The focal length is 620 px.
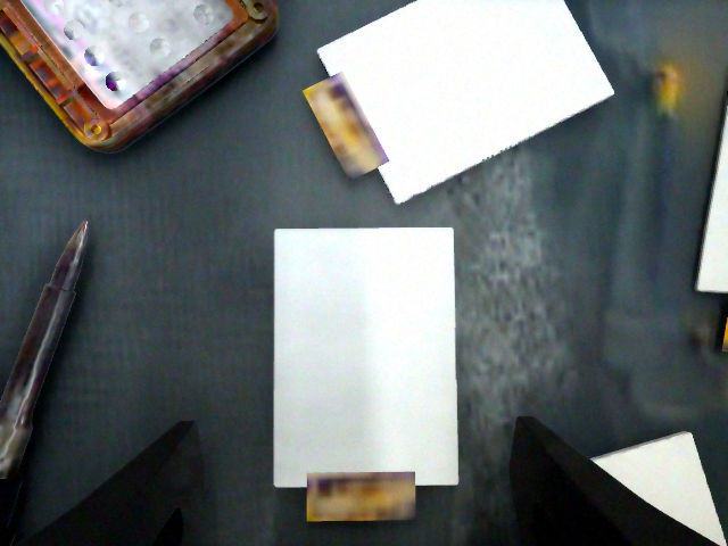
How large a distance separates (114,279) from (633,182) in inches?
4.88

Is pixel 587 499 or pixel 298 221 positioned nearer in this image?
pixel 587 499

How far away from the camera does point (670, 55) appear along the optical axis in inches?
5.86

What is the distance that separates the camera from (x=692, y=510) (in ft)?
0.451

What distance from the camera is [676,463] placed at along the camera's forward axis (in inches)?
5.45

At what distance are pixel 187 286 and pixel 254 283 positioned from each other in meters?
0.016

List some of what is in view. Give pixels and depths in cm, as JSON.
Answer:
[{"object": "loose white display panel", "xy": [432, 72], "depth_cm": 14.5}, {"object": "soldering iron", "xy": [16, 420], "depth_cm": 12.9}]

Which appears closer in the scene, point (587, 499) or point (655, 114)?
point (587, 499)

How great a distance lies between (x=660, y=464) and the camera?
5.44 inches

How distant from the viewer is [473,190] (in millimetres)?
146

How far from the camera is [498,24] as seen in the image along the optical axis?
14.6cm

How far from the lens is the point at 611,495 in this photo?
0.260 feet

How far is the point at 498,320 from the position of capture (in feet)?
0.470

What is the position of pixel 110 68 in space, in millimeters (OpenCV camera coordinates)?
(-57, -46, 139)

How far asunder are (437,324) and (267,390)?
4.2 cm

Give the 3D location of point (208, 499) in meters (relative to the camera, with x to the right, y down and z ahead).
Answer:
(-0.035, 0.051, 0.139)

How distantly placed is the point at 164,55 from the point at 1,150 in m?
0.045
